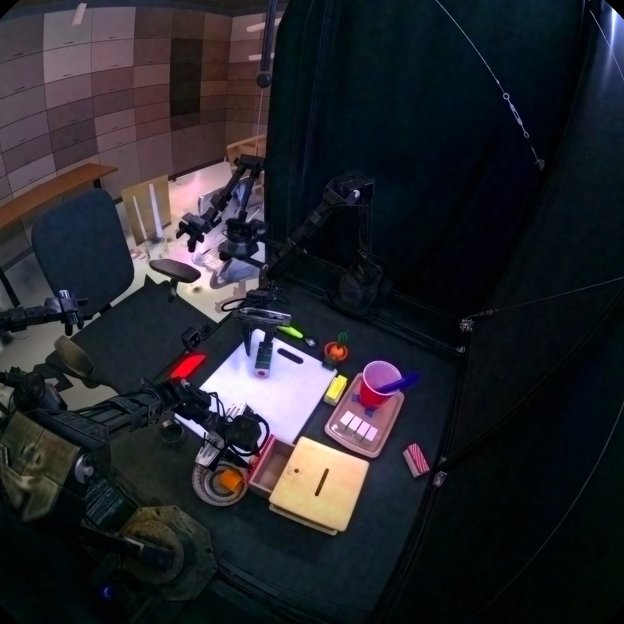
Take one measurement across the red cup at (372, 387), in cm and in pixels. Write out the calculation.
Real size ~ 13.0 cm
Edges: (358, 402), (394, 366)
Size in the image = sqrt((394 - 358)**2 + (402 - 366)**2) = 51 px
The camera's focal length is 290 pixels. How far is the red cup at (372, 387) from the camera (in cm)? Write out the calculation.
Depth = focal length * real size / size in the image = 290 * 13.0 / 51 = 73.9 cm
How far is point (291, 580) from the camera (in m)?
0.412
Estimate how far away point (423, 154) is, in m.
0.766
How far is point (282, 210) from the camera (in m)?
1.190
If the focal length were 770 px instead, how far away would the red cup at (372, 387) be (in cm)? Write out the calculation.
Depth = focal length * real size / size in the image = 770 * 13.0 / 51 = 196.3 cm
